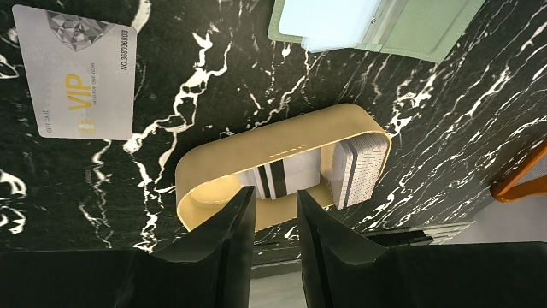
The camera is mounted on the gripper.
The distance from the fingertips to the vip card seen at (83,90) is 13 cm.
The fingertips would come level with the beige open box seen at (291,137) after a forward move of 8 cm.
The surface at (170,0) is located 11 cm from the end effector's fingertips.
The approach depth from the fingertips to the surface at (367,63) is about 13 cm.
